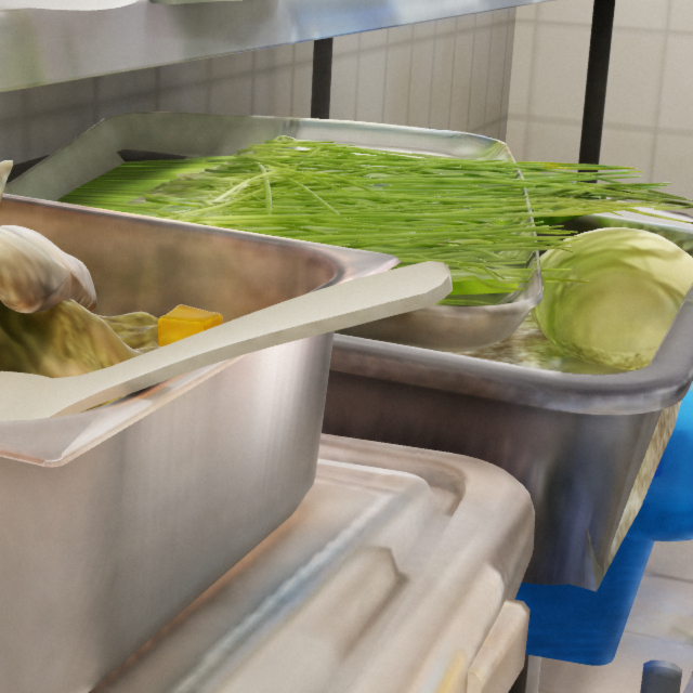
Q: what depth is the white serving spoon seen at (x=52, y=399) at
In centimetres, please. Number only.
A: 45.2
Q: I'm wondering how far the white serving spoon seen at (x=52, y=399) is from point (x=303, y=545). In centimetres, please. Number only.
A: 15.9
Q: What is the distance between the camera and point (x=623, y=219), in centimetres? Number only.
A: 101.5
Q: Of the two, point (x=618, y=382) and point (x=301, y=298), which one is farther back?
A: point (x=618, y=382)
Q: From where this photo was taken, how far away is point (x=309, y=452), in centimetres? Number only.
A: 58.6
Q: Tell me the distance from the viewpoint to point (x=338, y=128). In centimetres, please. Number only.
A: 115.2
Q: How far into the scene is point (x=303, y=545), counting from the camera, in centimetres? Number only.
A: 57.9
